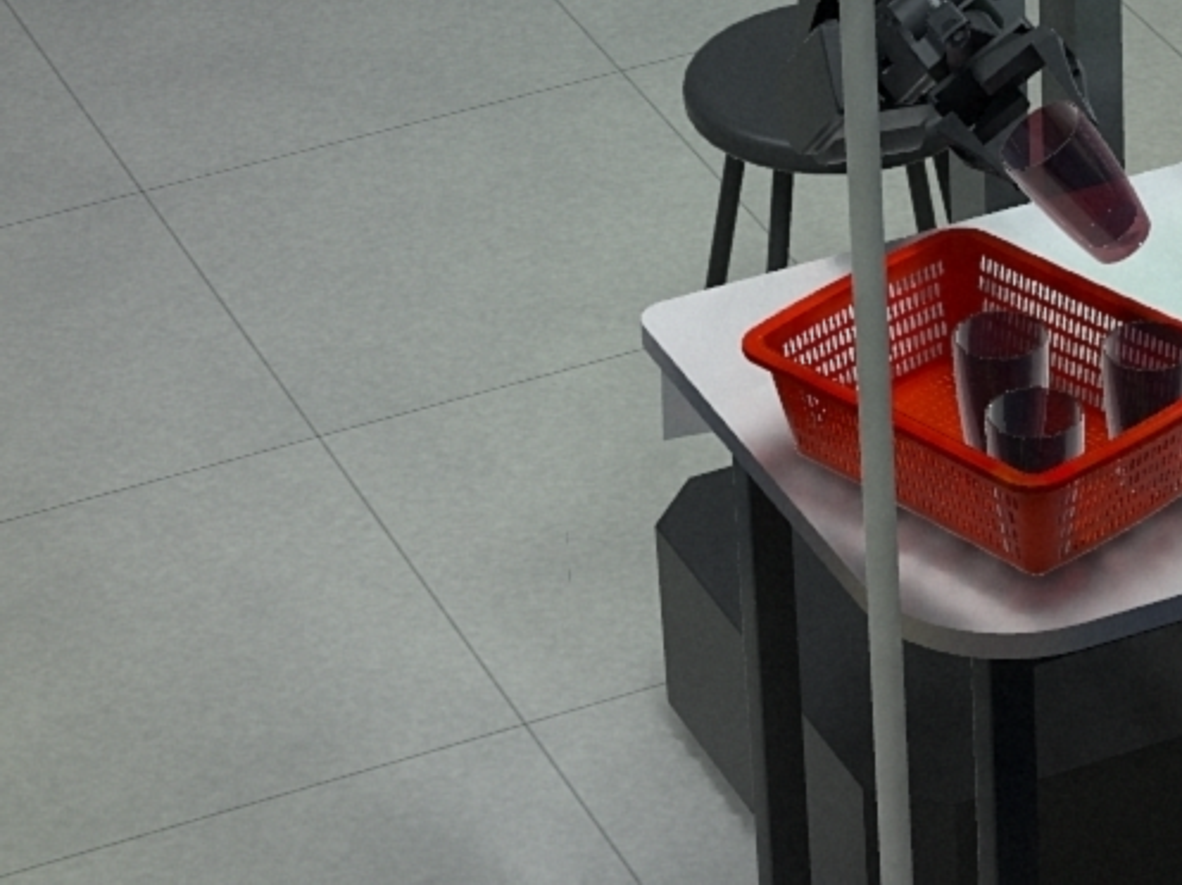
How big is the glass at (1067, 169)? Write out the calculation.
Physical size ~ 13.8 cm
Edge pixels: (1025, 118), (1136, 252)
Size in pixels = sqrt((1136 - 1025)**2 + (252 - 118)**2) = 174 px
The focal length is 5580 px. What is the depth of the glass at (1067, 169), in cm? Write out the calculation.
Depth = focal length * physical size / size in pixels = 5580 * 13.8 / 174 = 442.6 cm
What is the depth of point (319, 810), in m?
5.388
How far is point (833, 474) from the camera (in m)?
4.486
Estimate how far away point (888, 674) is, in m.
4.135
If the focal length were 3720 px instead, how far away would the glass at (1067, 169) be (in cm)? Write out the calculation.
Depth = focal length * physical size / size in pixels = 3720 * 13.8 / 174 = 295.0 cm
